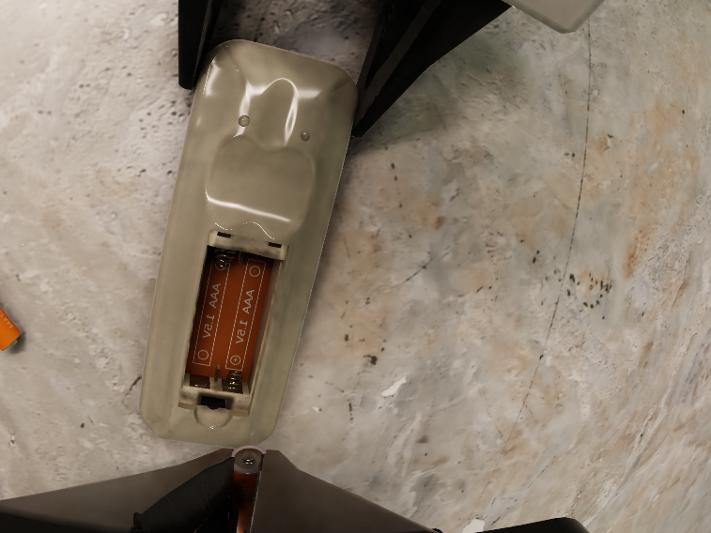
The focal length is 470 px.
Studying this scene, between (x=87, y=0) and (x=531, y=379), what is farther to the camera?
(x=531, y=379)

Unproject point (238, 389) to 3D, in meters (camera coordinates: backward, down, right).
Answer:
(-0.146, 0.040, -0.037)

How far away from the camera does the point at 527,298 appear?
0.195 m

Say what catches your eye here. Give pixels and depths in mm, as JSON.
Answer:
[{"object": "remote control", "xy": [262, 275], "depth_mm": 147}]

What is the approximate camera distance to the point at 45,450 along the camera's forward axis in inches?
5.72

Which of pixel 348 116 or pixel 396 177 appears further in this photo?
pixel 396 177

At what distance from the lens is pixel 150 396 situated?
139 mm

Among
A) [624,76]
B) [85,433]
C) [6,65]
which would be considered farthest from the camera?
[624,76]

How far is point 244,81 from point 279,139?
0.063ft

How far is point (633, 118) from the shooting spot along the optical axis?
195mm

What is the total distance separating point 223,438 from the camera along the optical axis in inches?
5.73

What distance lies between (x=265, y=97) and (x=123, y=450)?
0.138m

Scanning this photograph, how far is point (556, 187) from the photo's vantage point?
0.187 meters

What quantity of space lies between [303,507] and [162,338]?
96 millimetres

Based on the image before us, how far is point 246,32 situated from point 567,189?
0.143 metres

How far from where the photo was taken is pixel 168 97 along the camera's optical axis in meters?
0.135

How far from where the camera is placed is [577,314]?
20.7 cm

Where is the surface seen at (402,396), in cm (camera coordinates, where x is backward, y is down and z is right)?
(-18.6, 5.2, 2.0)
